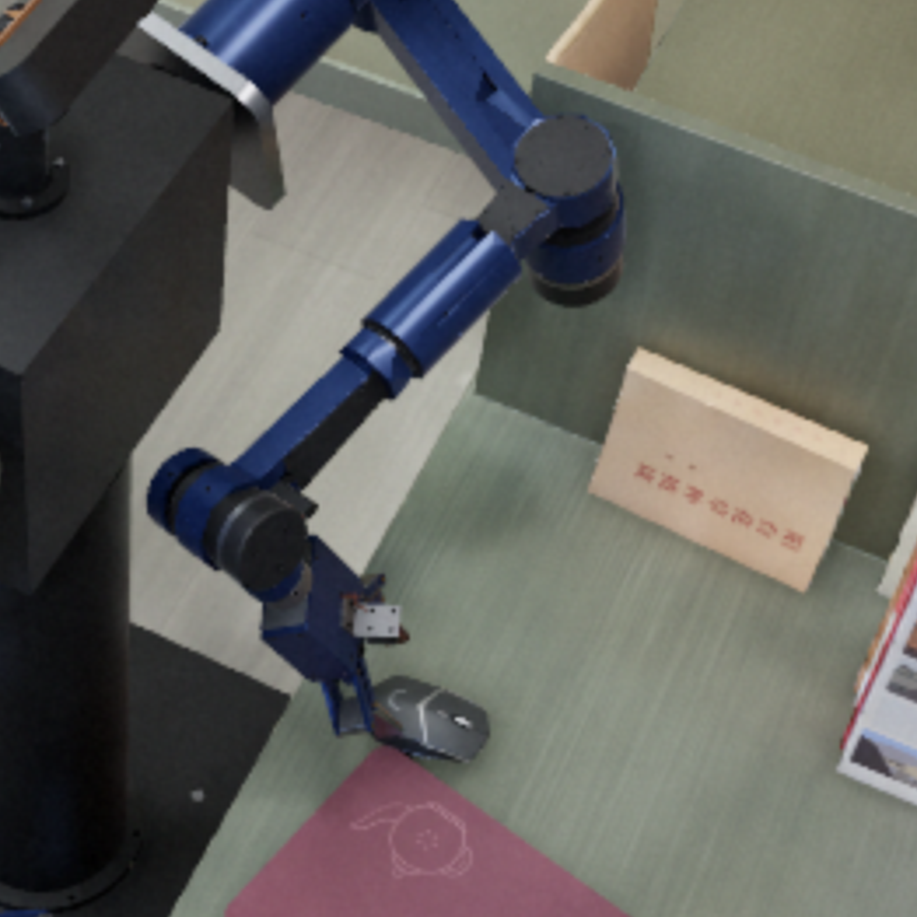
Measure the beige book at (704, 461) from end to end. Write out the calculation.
Physical size ≈ 20.9 cm
Edge pixels: (613, 422), (839, 520)
Size in the image = √((839 − 613)² + (520 − 422)²) = 246 px
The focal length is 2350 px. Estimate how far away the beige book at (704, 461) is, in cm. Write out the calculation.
Depth = focal length × physical size ÷ size in the image = 2350 × 20.9 ÷ 246 = 199.7 cm
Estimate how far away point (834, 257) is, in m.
1.843
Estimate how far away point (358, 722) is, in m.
1.795
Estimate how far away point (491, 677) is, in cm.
196.2
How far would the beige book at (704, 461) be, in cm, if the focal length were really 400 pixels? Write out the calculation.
Depth = focal length × physical size ÷ size in the image = 400 × 20.9 ÷ 246 = 34.0 cm
